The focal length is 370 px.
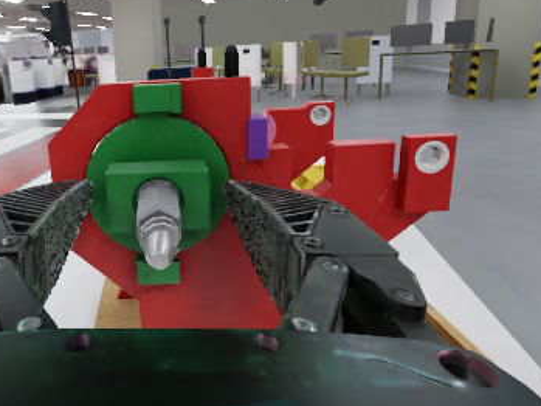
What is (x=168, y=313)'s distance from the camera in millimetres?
208

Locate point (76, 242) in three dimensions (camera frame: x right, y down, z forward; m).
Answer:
(-0.101, 0.022, 0.177)

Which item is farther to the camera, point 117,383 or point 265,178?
point 265,178

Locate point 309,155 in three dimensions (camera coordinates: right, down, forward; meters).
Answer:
(0.023, -0.042, 0.321)

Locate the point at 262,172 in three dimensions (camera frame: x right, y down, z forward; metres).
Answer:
(-0.008, -0.017, 0.192)

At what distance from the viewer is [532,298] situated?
189.8cm

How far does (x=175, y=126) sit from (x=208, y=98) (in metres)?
0.021

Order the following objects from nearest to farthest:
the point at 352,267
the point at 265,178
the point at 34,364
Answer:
the point at 34,364 < the point at 352,267 < the point at 265,178

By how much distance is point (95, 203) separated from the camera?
168mm

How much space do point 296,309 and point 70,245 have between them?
0.298 ft

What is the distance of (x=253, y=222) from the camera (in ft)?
0.472

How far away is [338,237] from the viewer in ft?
0.383

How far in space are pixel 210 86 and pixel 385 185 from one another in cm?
10.2

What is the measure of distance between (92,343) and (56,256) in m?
0.084

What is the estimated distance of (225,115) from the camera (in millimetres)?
175

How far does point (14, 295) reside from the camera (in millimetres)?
70

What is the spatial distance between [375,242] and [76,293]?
32.0 centimetres

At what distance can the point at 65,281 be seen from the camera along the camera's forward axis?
0.354m

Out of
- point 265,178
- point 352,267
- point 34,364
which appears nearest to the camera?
point 34,364

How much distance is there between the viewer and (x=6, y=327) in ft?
0.203

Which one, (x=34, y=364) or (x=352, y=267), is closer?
(x=34, y=364)

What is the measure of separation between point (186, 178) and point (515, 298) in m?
1.961

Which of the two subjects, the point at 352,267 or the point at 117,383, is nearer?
the point at 117,383
